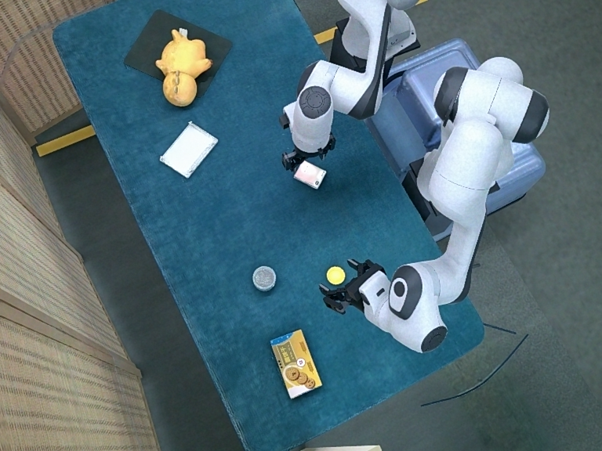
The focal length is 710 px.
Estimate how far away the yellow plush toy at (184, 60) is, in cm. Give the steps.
Actual size ≈ 19.3 cm
Edges: (165, 96), (196, 39)
Size in the image = √((196 − 165)² + (96 − 39)²) = 65 px
Depth = focal length × actual size / size in the image = 710 × 19.3 / 65 = 210.8 cm
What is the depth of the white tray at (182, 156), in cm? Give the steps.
Actual size ≈ 14.4 cm
Edges: (173, 169), (204, 130)
Size in the image = √((204 − 173)² + (169 − 130)²) = 50 px
Depth = focal length × actual size / size in the image = 710 × 14.4 / 50 = 204.5 cm
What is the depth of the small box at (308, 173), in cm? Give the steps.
Actual size ≈ 7.3 cm
Edges: (298, 169), (322, 180)
Size in the image = √((322 − 298)² + (180 − 169)²) = 26 px
Depth = focal length × actual size / size in the image = 710 × 7.3 / 26 = 199.3 cm
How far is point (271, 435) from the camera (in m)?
1.780
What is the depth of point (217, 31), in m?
2.124
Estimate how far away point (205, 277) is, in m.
1.894
